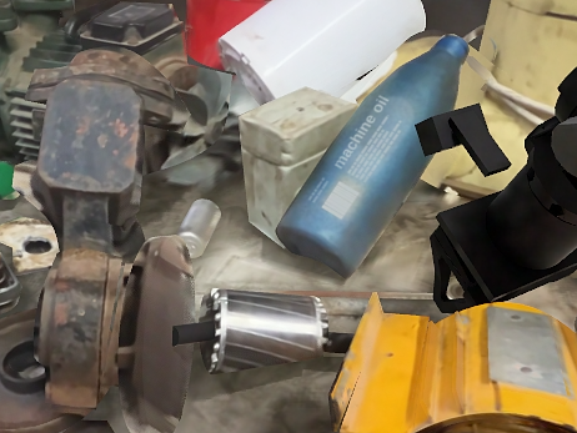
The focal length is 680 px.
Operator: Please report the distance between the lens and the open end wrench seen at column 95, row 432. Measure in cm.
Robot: 46.3cm
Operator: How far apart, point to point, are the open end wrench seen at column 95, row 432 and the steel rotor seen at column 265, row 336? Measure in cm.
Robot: 13.8cm
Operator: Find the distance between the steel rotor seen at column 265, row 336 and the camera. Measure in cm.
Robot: 45.0cm
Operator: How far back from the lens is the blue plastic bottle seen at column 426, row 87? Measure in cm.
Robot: 60.7cm
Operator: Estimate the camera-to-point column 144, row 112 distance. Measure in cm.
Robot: 45.9cm
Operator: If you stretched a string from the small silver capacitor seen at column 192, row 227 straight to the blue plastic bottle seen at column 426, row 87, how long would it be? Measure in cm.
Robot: 23.9cm
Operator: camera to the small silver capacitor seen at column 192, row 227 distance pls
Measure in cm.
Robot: 61.1cm
